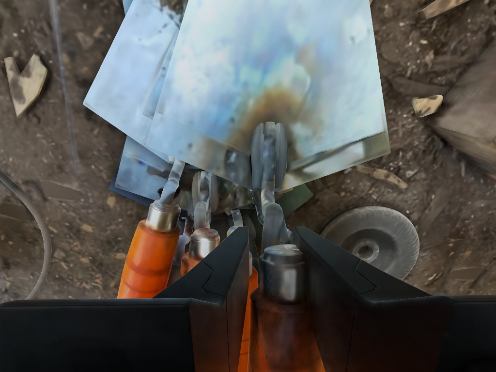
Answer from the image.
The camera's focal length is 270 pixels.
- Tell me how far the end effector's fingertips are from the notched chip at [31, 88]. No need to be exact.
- 8 inches
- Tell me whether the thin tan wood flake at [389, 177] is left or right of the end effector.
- Right
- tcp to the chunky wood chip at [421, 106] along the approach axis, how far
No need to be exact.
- 5 inches
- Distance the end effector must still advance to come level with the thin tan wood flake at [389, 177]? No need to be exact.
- 5 inches
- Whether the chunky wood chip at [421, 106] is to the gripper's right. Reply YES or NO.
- YES
